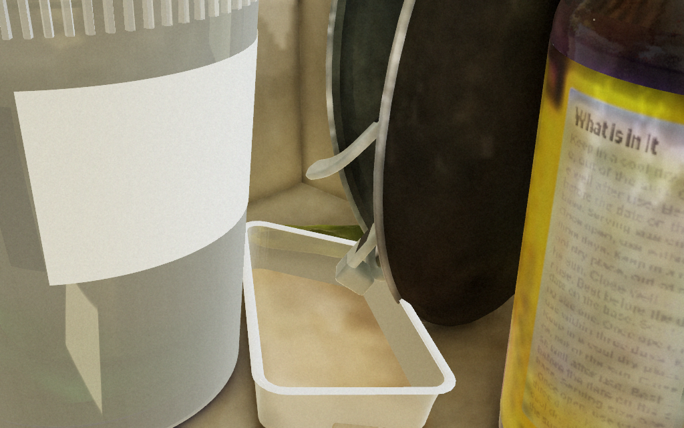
Give me the depth of the spot at pixel [578, 292]. Use millimetres. Just the number. Answer: 176
Give me the depth of the spot at pixel [296, 370]. Use millimetres. Just the number. Answer: 248
Give me the depth of the spot at pixel [325, 384]. Use millimetres. Just the number. Answer: 244
Give me the depth of the spot at pixel [363, 91]. Use millimetres. Just the number. Answer: 294
